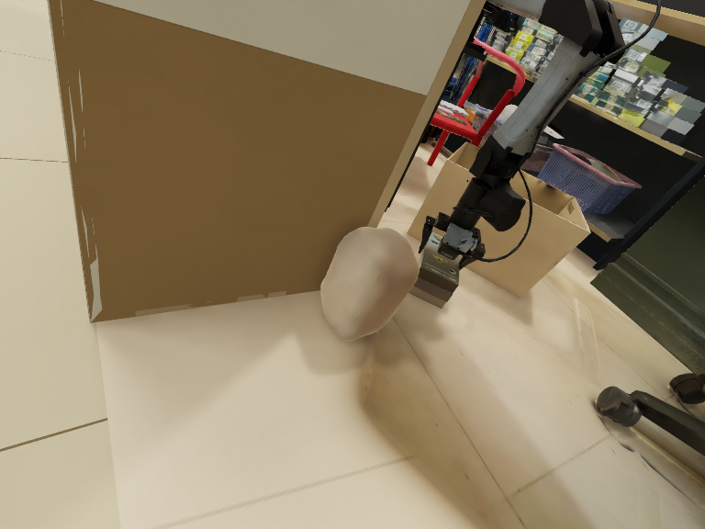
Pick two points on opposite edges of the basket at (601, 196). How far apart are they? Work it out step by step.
Physical size ≈ 31.4 cm
Edge pixels: (547, 160), (618, 202)
Size in pixels = √((618 - 547)² + (202 - 160)²) = 82 px
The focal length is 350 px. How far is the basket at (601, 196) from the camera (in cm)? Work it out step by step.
Depth = focal length × physical size / size in pixels = 350 × 31.4 / 82 = 134.0 cm
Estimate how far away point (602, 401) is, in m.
0.738
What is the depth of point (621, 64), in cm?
124.4
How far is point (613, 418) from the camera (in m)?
0.712
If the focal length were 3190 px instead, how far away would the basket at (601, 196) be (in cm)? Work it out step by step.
Depth = focal length × physical size / size in pixels = 3190 × 31.4 / 82 = 1221.5 cm
